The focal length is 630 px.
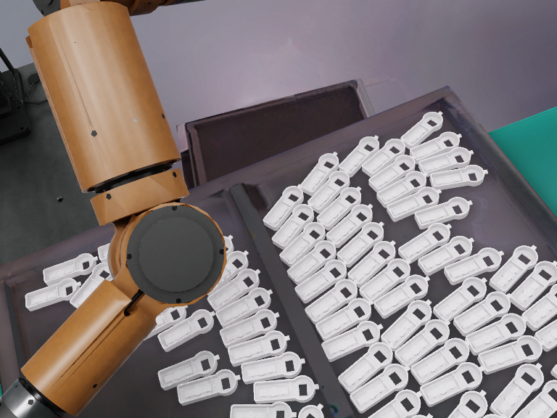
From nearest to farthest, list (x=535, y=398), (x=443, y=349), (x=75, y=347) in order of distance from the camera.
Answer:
1. (x=75, y=347)
2. (x=535, y=398)
3. (x=443, y=349)

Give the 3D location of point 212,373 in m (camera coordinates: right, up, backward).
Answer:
(-0.060, -0.150, -0.578)

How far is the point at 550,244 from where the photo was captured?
0.59 metres

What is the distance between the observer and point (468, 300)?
57.8 centimetres

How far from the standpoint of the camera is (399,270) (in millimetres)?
609

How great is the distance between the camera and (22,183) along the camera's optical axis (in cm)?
117.0

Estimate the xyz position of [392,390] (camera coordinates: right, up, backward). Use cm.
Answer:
(9.7, -15.5, -54.0)

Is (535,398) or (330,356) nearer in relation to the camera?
(535,398)

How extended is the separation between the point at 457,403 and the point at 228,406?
0.20m

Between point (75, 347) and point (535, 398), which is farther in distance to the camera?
point (535, 398)

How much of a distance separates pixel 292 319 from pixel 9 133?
87.1 cm

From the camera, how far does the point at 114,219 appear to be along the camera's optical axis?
0.49 meters

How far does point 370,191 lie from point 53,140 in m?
0.78

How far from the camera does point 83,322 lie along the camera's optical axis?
43.3 cm

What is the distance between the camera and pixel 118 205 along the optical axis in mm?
489

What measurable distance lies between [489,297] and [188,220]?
0.29m

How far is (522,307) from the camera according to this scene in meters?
0.56

